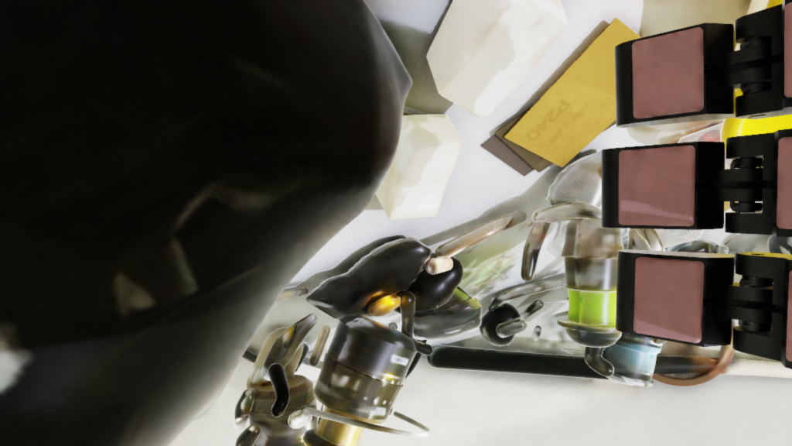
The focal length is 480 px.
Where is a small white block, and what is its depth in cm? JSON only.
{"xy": [493, 32], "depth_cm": 20.6}
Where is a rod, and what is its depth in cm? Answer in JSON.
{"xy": [552, 363], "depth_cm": 47.9}
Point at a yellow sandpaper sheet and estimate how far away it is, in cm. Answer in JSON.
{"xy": [584, 111], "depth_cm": 27.9}
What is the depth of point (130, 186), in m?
0.124
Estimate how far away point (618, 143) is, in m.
0.314
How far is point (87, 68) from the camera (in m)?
0.120
